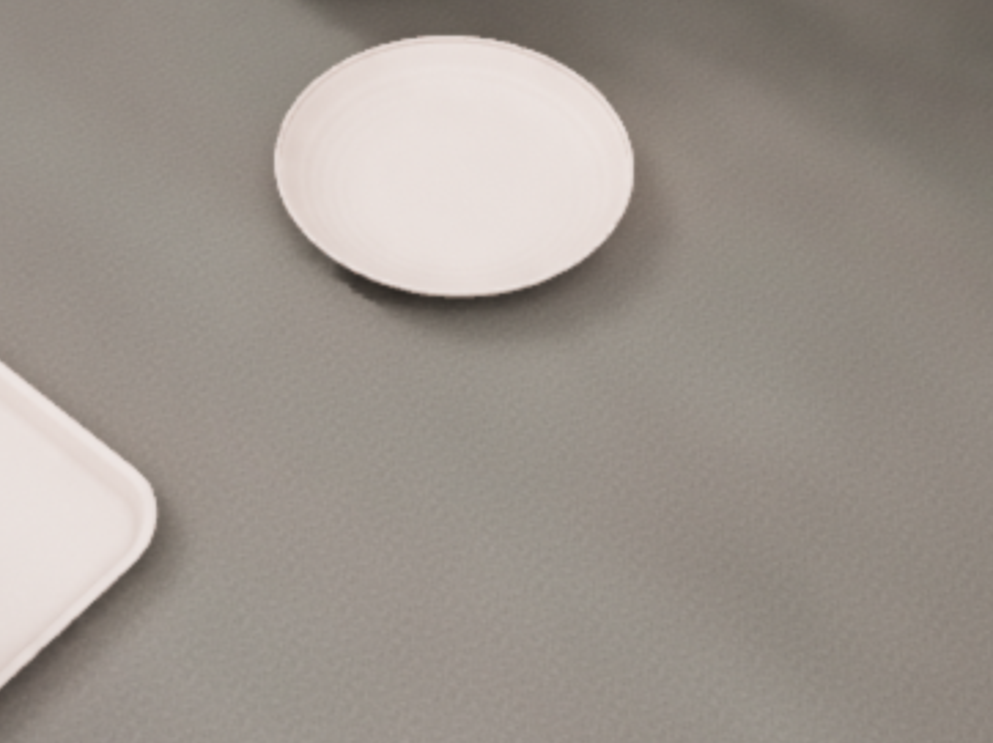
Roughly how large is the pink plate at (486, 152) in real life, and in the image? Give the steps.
Physical size ≈ 20.2 cm
Edges: (274, 165), (633, 165)
Size in pixels = 633 - 274 = 359 px
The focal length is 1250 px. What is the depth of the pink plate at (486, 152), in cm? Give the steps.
Depth = focal length · physical size / size in pixels = 1250 · 20.2 / 359 = 70.3 cm
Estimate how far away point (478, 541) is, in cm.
59.0
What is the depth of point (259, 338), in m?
0.652
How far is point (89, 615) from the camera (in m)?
0.552
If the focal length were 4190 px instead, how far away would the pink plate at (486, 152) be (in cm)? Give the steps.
Depth = focal length · physical size / size in pixels = 4190 · 20.2 / 359 = 235.8 cm
